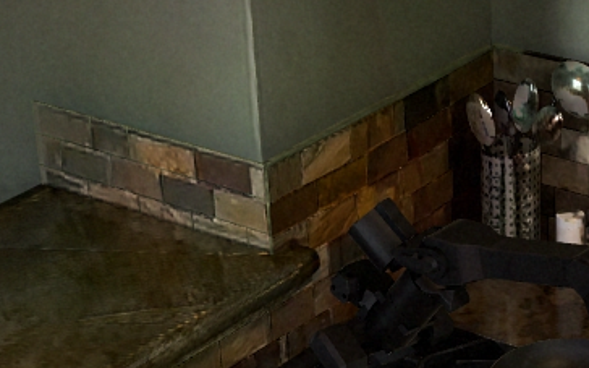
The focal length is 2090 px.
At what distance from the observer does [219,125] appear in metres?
2.72

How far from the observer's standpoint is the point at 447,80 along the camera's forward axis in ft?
9.72

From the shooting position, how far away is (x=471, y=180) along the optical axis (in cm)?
307.0

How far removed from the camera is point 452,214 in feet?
10.01

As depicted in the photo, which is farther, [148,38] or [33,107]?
[33,107]

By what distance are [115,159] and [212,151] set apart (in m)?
0.19

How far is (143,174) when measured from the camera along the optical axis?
2840 mm

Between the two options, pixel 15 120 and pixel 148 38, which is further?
pixel 15 120

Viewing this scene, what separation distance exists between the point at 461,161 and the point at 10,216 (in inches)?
25.89

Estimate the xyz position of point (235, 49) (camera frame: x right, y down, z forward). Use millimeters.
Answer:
(-75, -170, 2650)

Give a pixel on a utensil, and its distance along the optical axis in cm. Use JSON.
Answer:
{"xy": [583, 102], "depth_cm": 290.2}

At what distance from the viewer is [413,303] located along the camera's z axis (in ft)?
7.59

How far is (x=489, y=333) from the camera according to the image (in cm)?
285.2

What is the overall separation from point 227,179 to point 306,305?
0.21m

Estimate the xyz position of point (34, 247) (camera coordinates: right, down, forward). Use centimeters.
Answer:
(-34.8, 8.4, 279.5)

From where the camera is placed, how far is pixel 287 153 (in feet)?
8.91

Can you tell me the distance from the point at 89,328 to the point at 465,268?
21.79 inches
